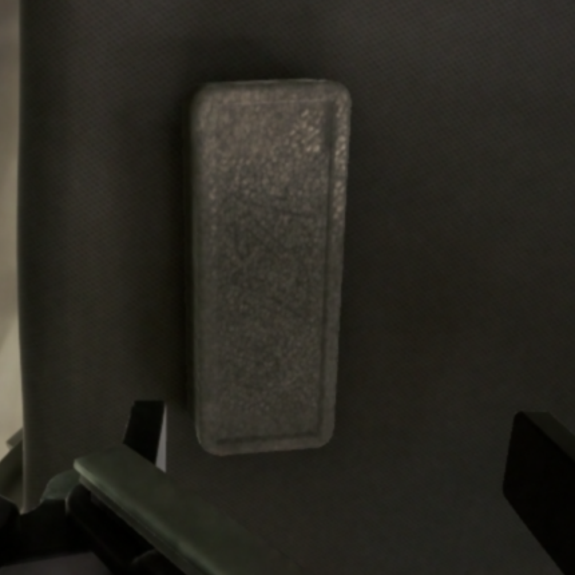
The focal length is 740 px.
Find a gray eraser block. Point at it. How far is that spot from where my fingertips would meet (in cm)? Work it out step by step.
Where the fingertips would meet: at (328, 425), depth ~ 17.3 cm
Gray eraser block: at (246, 385), depth ~ 25.7 cm
Ahead = object depth - fingertip depth = 25.7 - 17.3 = 8.4 cm
Right of the fingertips ~ -1.4 cm
Down from the fingertips ~ -0.2 cm
Distance = sqrt(ahead**2 + right**2 + down**2) = sqrt(8.4**2 + (-1.4)**2 + (-0.2)**2) = 8.5 cm
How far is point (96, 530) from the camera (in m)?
0.11
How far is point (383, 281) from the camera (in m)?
0.28
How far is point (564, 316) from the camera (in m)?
0.28
